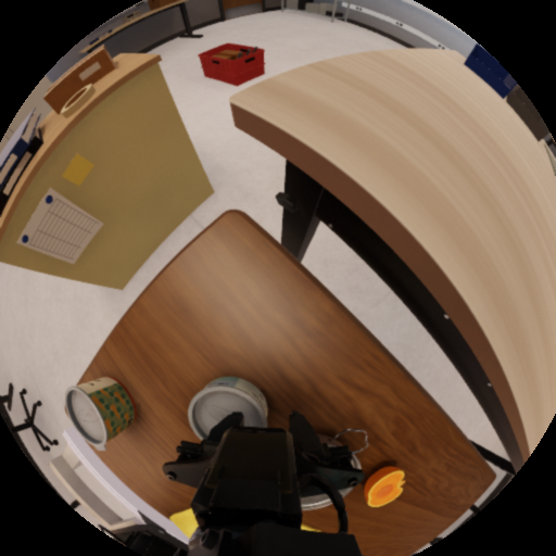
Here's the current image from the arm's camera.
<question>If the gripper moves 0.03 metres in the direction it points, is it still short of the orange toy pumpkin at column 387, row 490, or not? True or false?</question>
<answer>false</answer>
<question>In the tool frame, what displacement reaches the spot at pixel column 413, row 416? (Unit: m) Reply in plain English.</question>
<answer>Using the gripper's own axes, the move from the fingertips to the spot at pixel column 413, row 416 is 0.155 metres right, 0.036 metres down and 0.040 metres forward.</answer>
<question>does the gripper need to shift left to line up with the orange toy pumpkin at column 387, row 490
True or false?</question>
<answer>false</answer>
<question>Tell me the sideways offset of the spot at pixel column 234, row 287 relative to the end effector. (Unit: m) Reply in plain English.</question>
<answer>To line the gripper up with the spot at pixel column 234, row 287, it needs to move 0.031 metres left.</answer>
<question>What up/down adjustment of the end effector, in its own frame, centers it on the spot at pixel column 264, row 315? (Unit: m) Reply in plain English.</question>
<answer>For the arm to point straight at the spot at pixel column 264, row 315, its up/down shift in the tool frame is 0.083 metres up.</answer>
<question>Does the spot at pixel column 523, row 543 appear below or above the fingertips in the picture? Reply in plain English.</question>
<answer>The spot at pixel column 523, row 543 appears below the fingertips in the picture.</answer>
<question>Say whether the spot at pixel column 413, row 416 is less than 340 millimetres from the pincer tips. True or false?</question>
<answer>true</answer>
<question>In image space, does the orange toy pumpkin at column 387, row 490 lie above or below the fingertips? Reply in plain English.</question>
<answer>The orange toy pumpkin at column 387, row 490 appears below the fingertips in the 2D image.</answer>
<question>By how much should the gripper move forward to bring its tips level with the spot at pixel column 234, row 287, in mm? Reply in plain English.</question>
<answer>The spot at pixel column 234, row 287 lies ahead of the gripper tips, along the gripper axis, by 41 millimetres.</answer>
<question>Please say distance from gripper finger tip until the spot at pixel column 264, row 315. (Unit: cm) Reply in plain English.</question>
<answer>From the fingertips, the distance to the spot at pixel column 264, row 315 comes to 9.3 centimetres.</answer>
